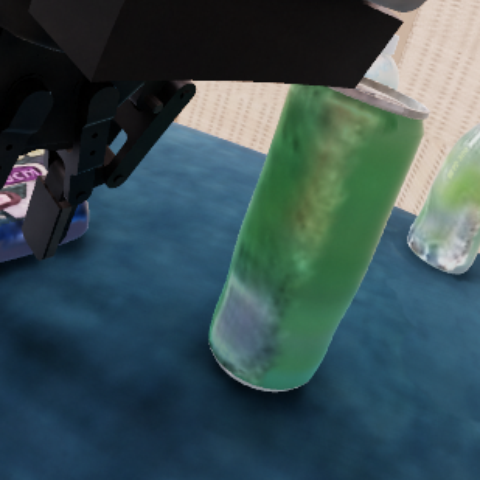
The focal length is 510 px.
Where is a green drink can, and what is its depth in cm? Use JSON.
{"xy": [348, 177], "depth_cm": 17.4}
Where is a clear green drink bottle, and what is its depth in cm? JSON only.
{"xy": [463, 210], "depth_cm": 37.3}
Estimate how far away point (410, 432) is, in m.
0.238
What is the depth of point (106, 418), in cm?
20.0
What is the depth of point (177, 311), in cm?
27.1
